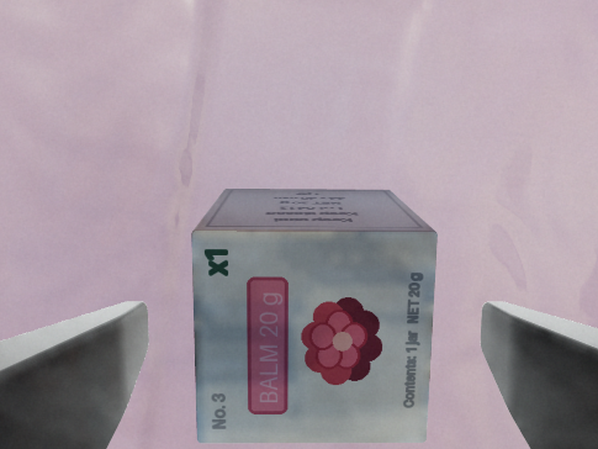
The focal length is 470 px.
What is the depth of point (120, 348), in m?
0.084
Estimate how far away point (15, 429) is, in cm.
5.8
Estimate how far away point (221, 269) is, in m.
0.086
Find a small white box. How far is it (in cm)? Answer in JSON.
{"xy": [302, 269], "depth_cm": 8.6}
